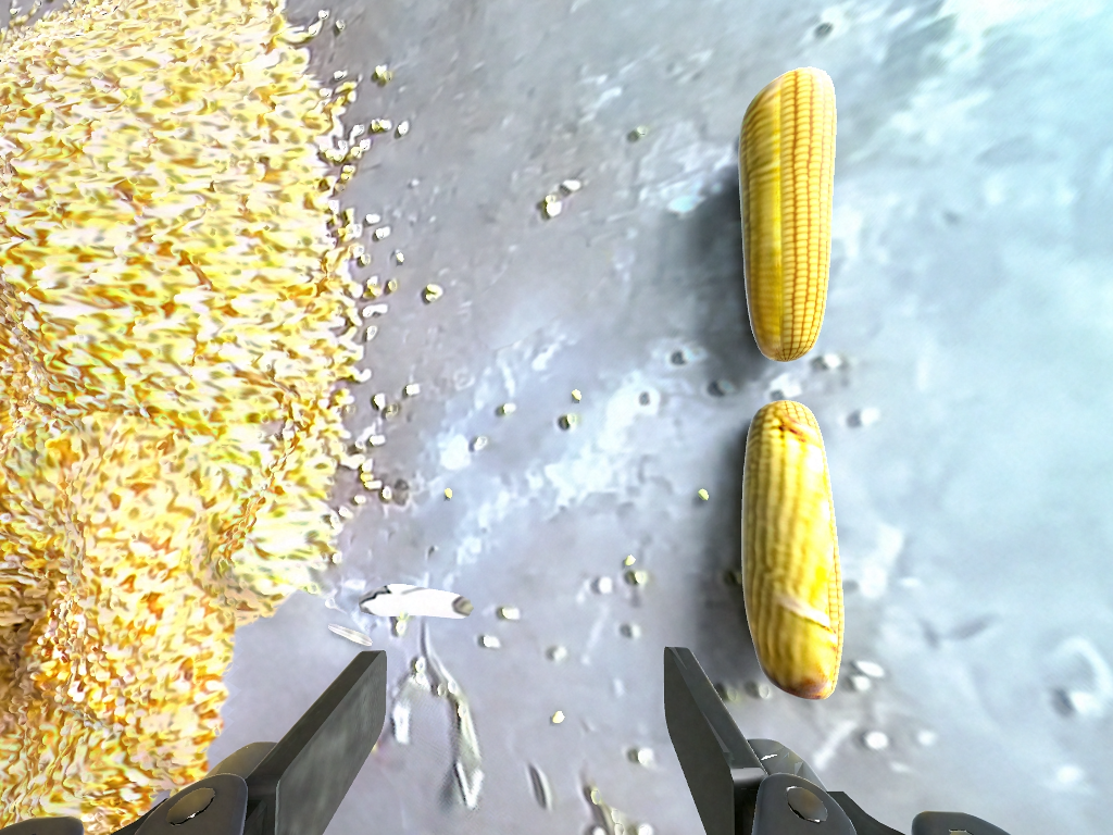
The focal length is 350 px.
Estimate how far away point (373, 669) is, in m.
0.089
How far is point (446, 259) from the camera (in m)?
0.331
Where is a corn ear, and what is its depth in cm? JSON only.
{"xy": [788, 136], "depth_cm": 22.9}
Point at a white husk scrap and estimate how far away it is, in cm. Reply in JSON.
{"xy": [384, 600], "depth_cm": 31.8}
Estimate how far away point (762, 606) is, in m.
0.230
